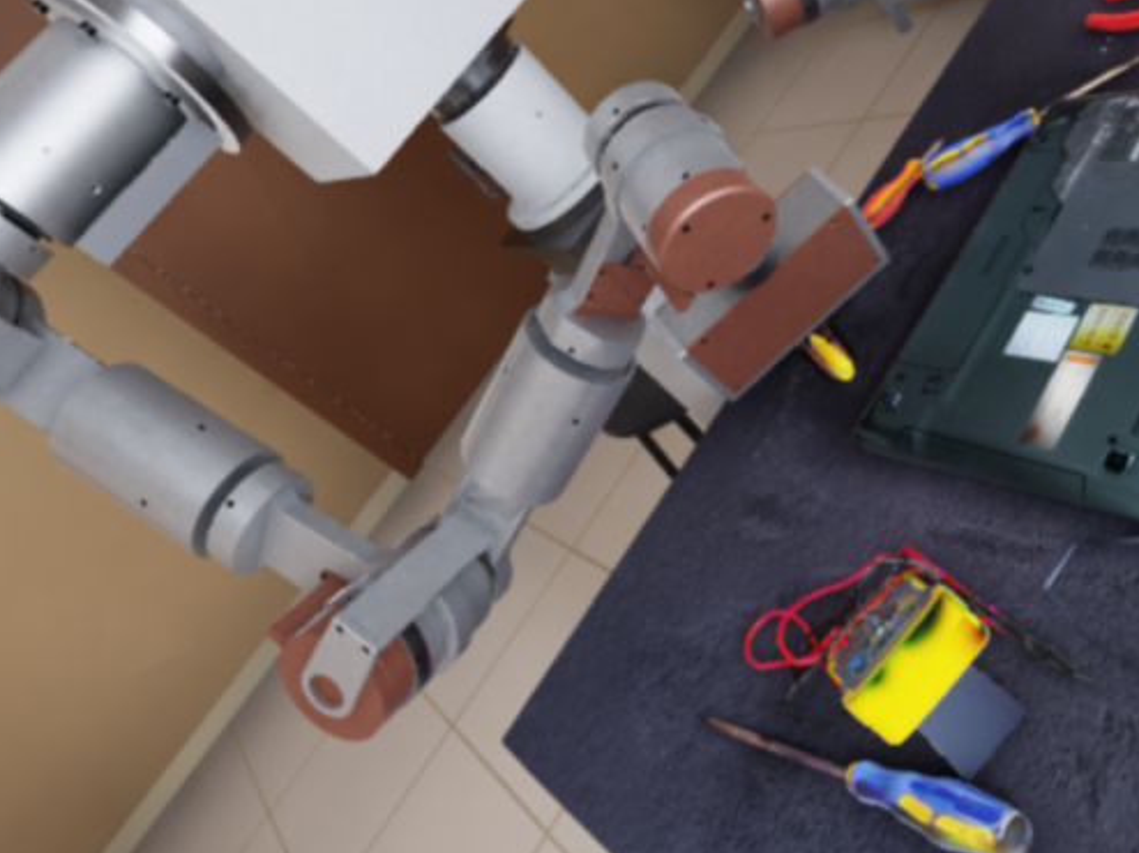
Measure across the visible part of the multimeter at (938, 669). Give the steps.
Physical size ≈ 7.2 cm
Opposite edges: (882, 737), (979, 622)
Apparent size = √((979 - 882)² + (737 - 622)²) = 150 px
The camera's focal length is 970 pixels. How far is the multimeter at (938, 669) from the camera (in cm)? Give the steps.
Depth = focal length · physical size / apparent size = 970 · 7.2 / 150 = 46.6 cm
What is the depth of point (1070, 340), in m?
0.620
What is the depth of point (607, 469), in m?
2.337
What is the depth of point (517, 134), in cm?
81.9
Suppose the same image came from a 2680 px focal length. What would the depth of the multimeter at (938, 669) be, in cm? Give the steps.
Depth = focal length · physical size / apparent size = 2680 · 7.2 / 150 = 128.6 cm
